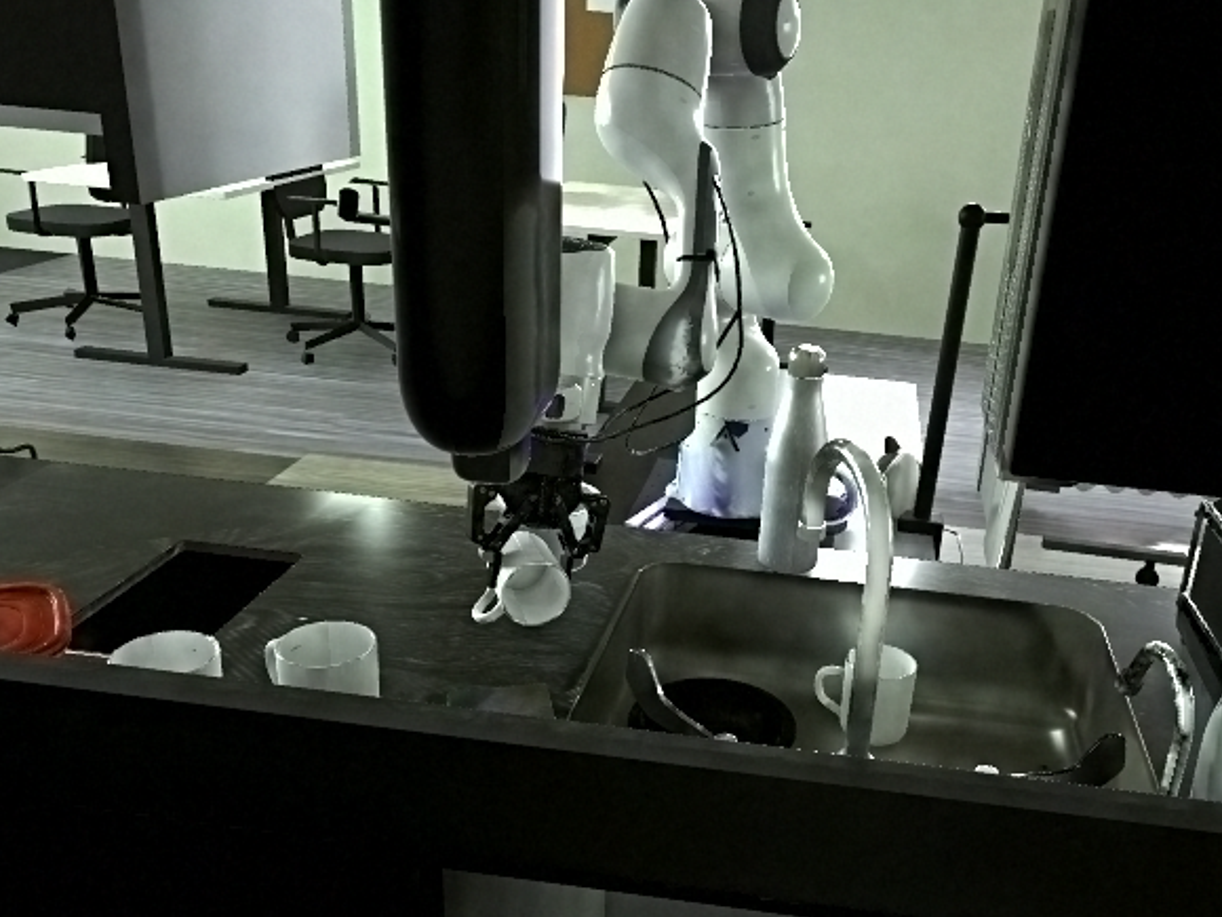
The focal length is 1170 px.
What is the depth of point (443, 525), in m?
1.40
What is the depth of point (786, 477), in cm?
129.8
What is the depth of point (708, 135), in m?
1.43
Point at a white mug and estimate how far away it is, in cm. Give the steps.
Pixel: (538, 593)
Endpoints: (512, 621), (548, 548)
Span in pixels = √((548 - 512)² + (621 - 548)²) = 81 px
Real span ≈ 8.2 cm
Distance from the camera = focal length × real span / span in pixels = 1170 × 8.2 / 81 = 118.4 cm
